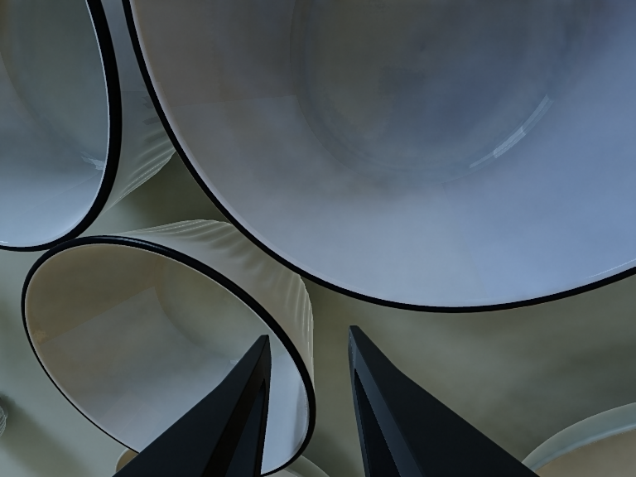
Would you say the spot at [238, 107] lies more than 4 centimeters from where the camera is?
Yes

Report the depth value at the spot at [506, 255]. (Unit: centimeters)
6.9 centimeters

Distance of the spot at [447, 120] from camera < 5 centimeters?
No

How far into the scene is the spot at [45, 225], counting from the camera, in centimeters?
9.9 centimeters

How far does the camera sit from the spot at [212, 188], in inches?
2.6 inches

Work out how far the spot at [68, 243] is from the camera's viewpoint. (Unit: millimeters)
86 millimeters

